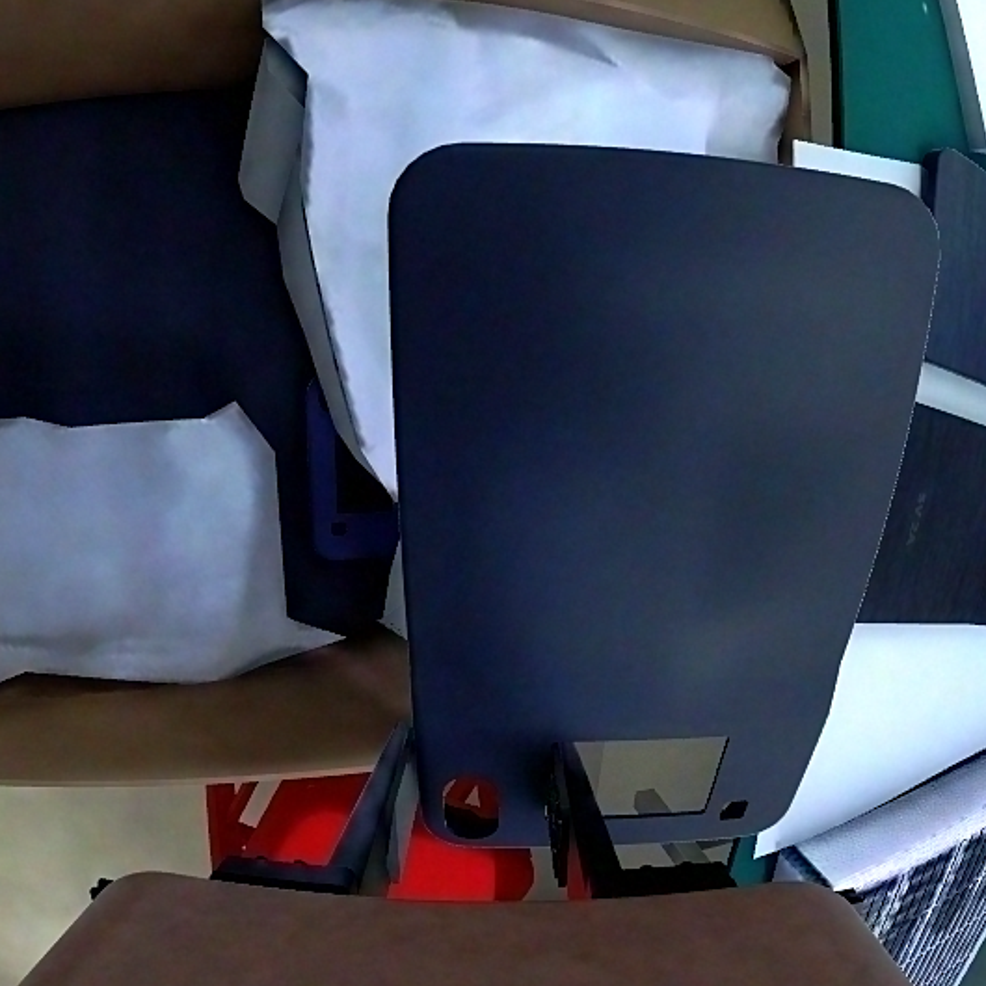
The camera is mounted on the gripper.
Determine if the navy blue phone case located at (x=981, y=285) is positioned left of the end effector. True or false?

False.

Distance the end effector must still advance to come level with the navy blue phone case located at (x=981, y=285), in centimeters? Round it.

13 cm.

